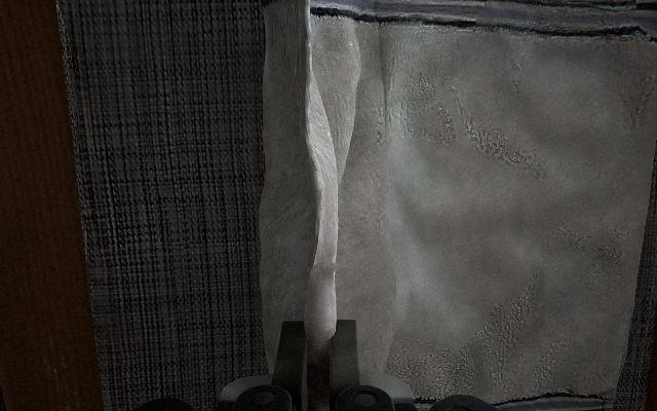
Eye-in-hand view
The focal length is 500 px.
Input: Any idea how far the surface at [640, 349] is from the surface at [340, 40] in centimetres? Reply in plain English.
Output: 26 cm
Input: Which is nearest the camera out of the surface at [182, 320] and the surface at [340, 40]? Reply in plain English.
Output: It looks like the surface at [340, 40] is nearer.
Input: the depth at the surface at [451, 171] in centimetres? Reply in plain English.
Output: 27 cm.
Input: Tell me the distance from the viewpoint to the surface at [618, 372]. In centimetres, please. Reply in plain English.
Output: Depth: 30 cm.
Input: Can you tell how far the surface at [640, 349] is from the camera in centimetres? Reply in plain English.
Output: I'd estimate 30 cm.
